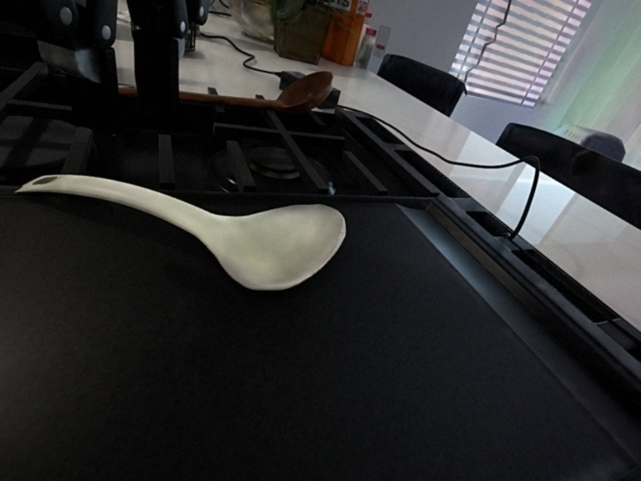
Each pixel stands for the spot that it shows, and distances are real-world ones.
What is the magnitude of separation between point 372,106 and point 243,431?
28.07 inches

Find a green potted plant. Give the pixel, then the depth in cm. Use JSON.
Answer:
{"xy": [295, 24], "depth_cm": 89.8}

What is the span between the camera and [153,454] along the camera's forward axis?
0.12m

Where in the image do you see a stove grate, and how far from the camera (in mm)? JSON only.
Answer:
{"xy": [243, 131], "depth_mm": 361}

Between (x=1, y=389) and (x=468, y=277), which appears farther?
(x=468, y=277)

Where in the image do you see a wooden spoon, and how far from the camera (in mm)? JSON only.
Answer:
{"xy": [305, 99], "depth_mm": 466}

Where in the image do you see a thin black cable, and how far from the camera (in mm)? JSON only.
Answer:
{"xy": [536, 172], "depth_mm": 315}

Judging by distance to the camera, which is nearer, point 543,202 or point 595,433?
point 595,433

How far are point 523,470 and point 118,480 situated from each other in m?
0.15

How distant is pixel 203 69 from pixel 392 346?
0.65 m

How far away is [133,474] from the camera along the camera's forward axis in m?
0.11

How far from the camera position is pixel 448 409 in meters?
0.15

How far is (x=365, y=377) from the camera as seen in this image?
15.9cm

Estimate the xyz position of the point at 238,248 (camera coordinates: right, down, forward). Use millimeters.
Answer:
(-47, 5, 200)

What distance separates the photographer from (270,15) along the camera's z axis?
101.6cm

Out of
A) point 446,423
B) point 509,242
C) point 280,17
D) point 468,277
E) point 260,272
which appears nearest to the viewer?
point 446,423

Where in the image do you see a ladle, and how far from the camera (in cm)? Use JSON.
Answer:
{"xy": [298, 253], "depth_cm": 20.8}

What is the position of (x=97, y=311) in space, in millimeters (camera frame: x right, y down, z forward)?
(-98, 31, 155)

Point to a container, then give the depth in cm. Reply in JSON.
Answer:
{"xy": [365, 52], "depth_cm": 111.4}

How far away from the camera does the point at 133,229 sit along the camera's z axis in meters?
0.20

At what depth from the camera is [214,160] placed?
38.4cm

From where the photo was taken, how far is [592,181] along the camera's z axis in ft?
2.38

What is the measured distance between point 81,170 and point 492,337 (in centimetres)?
27.9
